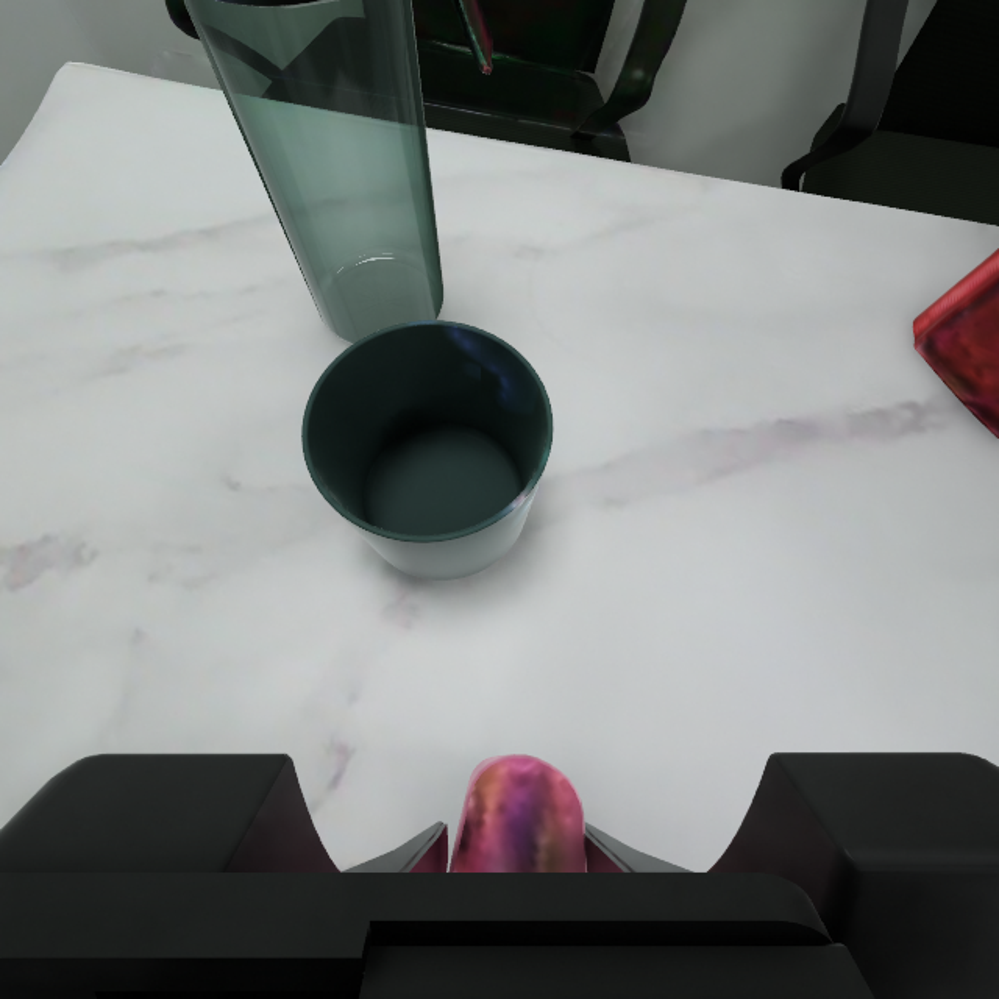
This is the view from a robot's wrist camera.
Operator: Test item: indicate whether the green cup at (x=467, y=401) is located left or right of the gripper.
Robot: left
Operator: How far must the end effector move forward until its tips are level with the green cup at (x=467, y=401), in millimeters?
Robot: 164
